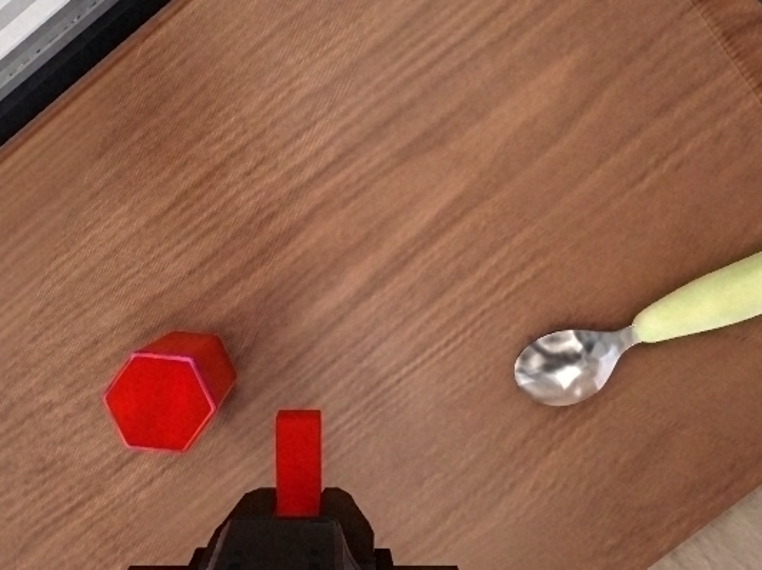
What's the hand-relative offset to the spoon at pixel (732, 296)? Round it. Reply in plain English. 18 centimetres right, 8 centimetres up and 2 centimetres forward in the hand's frame.
